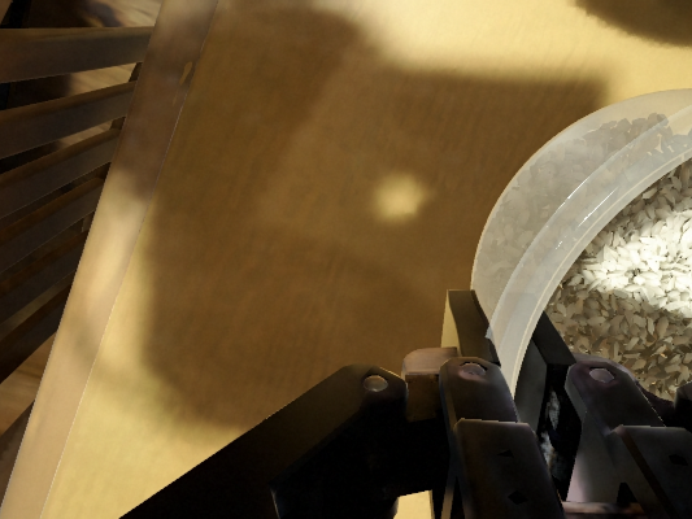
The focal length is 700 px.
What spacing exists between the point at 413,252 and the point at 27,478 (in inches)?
10.63

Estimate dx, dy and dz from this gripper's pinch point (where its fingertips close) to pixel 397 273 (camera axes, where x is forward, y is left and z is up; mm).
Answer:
(218, 5, 9)

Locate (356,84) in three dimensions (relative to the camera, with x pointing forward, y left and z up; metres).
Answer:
(0.351, -0.005, 0.088)

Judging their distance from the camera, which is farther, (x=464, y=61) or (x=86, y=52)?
(x=86, y=52)

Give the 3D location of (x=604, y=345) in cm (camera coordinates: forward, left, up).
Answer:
(20.8, -7.8, -2.6)

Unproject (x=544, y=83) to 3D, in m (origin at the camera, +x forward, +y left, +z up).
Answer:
(0.356, -0.102, 0.090)

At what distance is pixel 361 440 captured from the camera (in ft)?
0.391

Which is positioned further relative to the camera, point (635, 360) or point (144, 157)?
point (144, 157)

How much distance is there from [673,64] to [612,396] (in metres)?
0.294

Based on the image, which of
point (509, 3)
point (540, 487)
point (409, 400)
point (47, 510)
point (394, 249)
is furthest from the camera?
point (47, 510)

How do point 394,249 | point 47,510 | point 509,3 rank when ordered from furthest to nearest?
point 47,510 → point 394,249 → point 509,3

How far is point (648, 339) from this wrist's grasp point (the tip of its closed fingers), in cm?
6.6

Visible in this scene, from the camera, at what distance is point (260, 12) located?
0.336 meters

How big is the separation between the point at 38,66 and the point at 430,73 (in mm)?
195

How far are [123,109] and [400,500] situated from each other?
0.338 metres

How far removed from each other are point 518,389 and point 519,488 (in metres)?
0.065

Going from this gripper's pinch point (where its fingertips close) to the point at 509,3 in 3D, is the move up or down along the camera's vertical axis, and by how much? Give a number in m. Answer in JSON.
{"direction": "up", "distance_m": 0.143}

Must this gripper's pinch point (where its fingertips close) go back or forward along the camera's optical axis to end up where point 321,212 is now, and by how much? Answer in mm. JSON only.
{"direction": "forward", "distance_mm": 202}

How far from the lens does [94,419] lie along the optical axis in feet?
1.360

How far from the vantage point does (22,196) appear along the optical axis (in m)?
0.417

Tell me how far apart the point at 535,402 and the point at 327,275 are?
253 millimetres

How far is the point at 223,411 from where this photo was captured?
0.418 meters

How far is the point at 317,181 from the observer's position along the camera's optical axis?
1.208 feet

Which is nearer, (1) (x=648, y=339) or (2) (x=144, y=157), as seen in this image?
(1) (x=648, y=339)

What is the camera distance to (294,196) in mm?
371

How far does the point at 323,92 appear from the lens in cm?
35.2

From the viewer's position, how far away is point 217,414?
41.8cm
